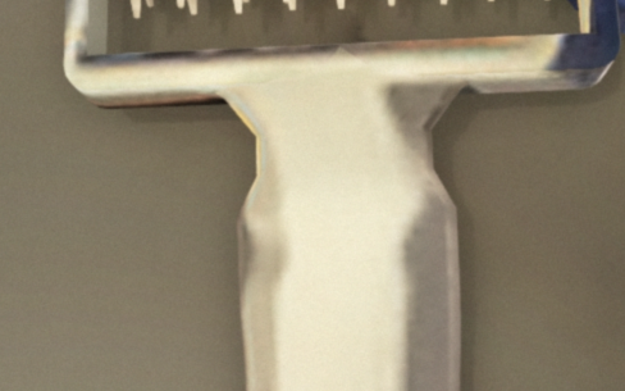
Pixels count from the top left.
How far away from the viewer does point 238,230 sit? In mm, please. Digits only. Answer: 188
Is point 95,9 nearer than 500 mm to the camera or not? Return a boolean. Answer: True
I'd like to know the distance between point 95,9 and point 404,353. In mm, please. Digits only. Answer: 102
